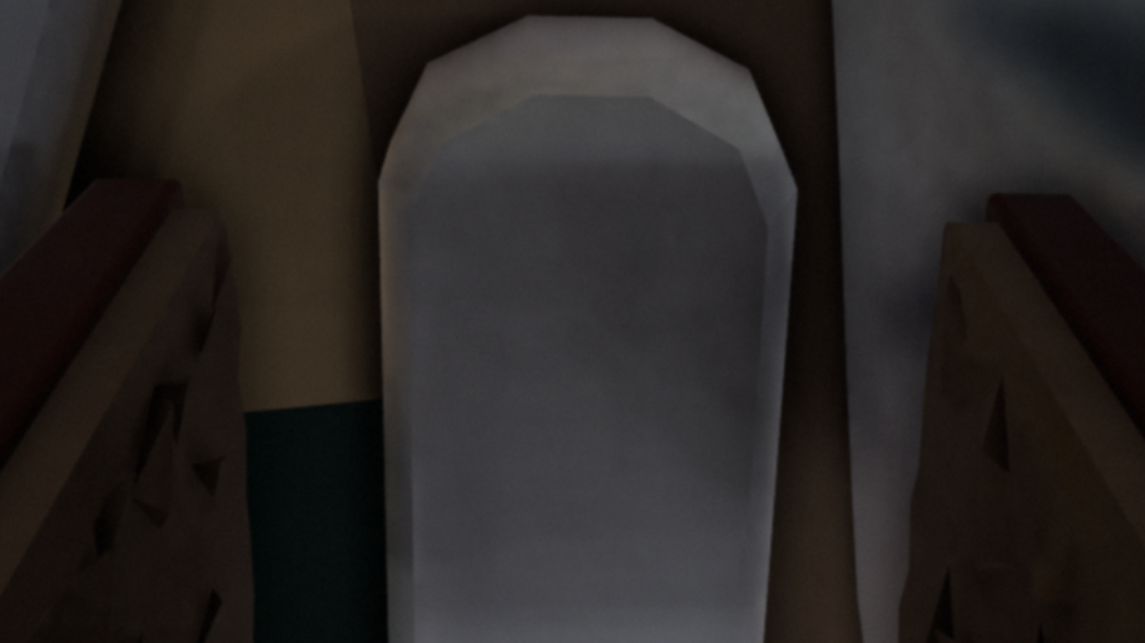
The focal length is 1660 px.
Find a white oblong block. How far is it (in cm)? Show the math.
Location: (624, 581)
Edge pixels: (383, 406), (780, 406)
Size in the image = 780 - 383 = 397 px
True size ≈ 1.9 cm
Depth = focal length * true size / size in the image = 1660 * 1.9 / 397 = 7.9 cm
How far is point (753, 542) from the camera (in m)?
0.081
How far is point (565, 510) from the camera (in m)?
0.079
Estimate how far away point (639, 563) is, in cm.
8.0
